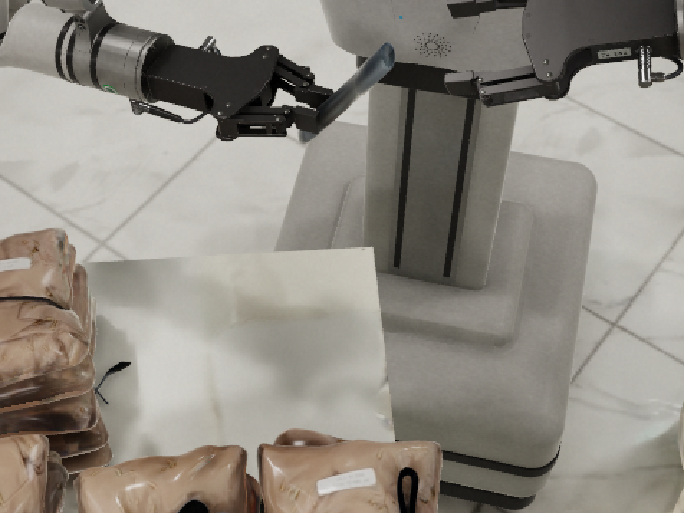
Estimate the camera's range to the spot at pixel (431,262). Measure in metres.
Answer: 1.94 meters
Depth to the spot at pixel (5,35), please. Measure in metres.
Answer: 1.09 meters
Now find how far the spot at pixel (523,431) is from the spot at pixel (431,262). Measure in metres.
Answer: 0.28 meters
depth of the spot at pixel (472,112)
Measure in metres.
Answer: 1.66 meters
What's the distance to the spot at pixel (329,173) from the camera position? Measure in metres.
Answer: 2.16 meters
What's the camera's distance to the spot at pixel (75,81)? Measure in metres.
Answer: 1.05 meters
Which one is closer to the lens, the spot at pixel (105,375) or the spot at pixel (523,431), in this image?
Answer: the spot at pixel (105,375)
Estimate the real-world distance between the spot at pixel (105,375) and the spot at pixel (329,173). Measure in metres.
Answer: 1.01 meters
